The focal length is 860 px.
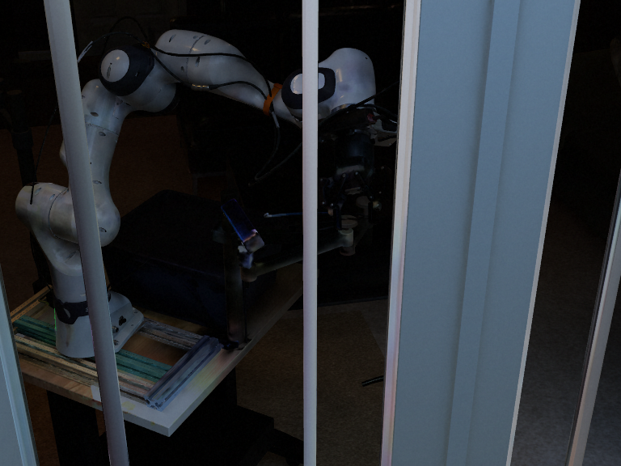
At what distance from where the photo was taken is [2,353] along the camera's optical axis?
134.7 centimetres

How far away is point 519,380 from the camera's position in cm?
161.7

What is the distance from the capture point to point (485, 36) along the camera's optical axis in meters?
1.284

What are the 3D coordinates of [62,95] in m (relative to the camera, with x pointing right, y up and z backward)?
(-0.346, 0.193, -1.184)

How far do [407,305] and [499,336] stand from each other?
199mm

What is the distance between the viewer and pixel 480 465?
1.701 meters

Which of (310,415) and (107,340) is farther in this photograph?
(310,415)

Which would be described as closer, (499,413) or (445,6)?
(445,6)

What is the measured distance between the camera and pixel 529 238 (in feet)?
4.818

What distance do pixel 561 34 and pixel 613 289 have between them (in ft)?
1.668

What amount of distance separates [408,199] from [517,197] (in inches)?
7.31

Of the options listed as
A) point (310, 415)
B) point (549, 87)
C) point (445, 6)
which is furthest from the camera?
point (310, 415)

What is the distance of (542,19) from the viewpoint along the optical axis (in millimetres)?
1286

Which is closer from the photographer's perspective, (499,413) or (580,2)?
(580,2)

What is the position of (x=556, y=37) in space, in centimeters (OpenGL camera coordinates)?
(36.9, 29.3, -130.5)

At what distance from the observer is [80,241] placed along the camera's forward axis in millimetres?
1295

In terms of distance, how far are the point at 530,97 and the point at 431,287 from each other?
357mm

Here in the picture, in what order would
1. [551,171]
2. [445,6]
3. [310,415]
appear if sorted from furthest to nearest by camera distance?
1. [310,415]
2. [551,171]
3. [445,6]

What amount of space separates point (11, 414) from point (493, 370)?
85.3 centimetres

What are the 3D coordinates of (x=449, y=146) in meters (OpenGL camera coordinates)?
(0.219, 0.136, -1.356)

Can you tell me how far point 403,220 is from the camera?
4.620 ft

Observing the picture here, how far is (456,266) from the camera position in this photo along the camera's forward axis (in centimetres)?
146.7

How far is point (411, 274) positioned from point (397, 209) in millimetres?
122
